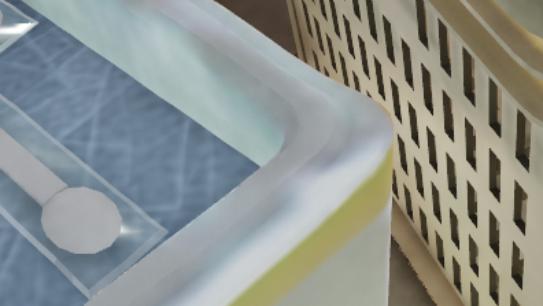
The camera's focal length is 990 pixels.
The distance from the surface at [420, 73] to the surface at [157, 272] is 24.0 centimeters.
The distance from the surface at [357, 261] to the surface at [34, 37] is 17.7 centimeters.
The distance from the surface at [180, 188] to the surface at [13, 91] is 9.7 centimeters.
The surface at [157, 272] is at a depth of 29.5 centimeters.
Looking through the camera, the surface at [269, 212] is about 31.1 centimeters away.
Of the surface at [420, 73] and the surface at [180, 188], the one sitting further away is the surface at [420, 73].
